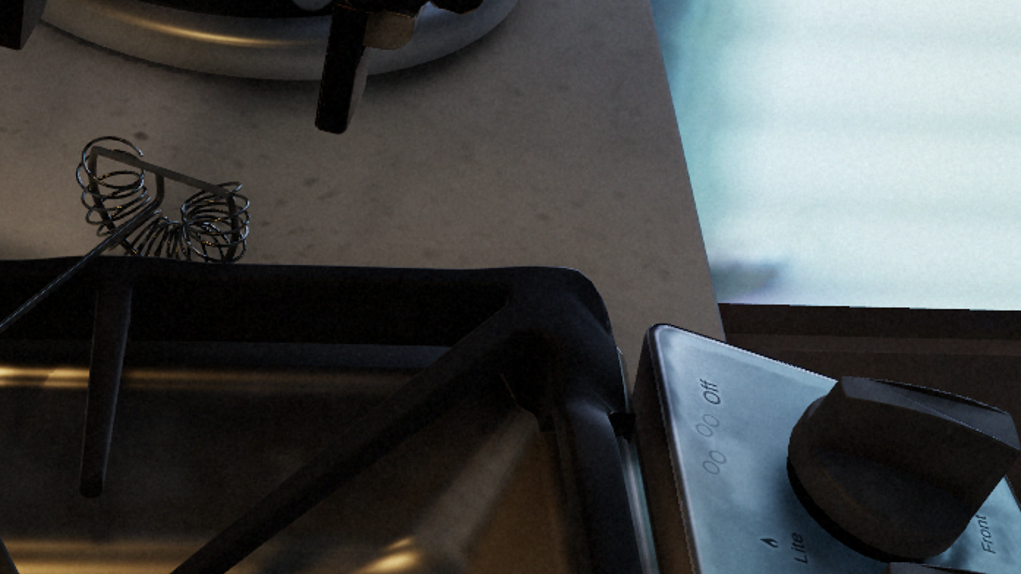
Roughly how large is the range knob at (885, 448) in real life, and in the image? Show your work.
Physical size ~ 5.4 cm
Edge pixels: (817, 398), (974, 514)
Apparent size = sqrt((974 - 817)**2 + (514 - 398)**2) = 195 px
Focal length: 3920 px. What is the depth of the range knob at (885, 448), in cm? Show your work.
Depth = focal length * physical size / apparent size = 3920 * 5.4 / 195 = 108.6 cm
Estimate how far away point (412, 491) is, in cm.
105.3
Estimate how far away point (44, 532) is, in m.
1.039
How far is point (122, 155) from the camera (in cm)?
104.6
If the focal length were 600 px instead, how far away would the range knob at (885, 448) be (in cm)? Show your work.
Depth = focal length * physical size / apparent size = 600 * 5.4 / 195 = 16.6 cm
